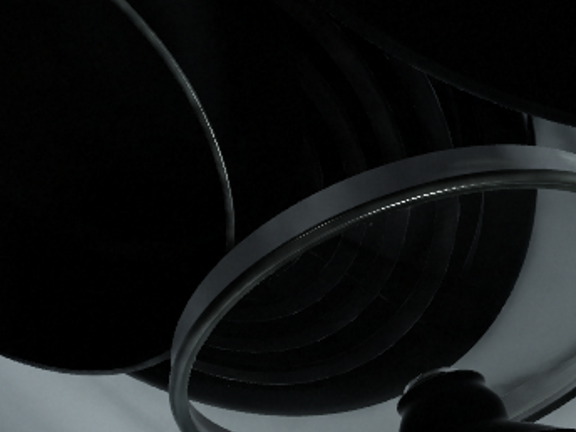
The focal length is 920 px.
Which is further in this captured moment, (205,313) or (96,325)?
(96,325)

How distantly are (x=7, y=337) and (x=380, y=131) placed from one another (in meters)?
0.136

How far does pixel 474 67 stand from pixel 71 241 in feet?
0.592

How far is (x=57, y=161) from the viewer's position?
0.324 m

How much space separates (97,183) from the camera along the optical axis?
1.059ft

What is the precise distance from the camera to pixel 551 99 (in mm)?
204

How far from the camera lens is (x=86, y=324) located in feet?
0.992

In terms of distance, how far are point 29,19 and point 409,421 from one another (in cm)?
17.1

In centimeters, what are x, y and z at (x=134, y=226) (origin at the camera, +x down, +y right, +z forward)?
(0.4, -5.5, 32.8)

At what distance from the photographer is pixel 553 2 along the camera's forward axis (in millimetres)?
225

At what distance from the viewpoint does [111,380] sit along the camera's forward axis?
40.4 cm

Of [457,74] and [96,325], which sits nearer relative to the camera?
[457,74]

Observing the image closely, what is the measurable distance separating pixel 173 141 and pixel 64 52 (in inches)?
1.74

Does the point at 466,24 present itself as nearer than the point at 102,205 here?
Yes

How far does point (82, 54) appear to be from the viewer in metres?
0.295

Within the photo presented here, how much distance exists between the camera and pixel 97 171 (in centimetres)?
32.0

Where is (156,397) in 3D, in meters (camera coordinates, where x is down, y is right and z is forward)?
(0.080, -0.058, 0.400)
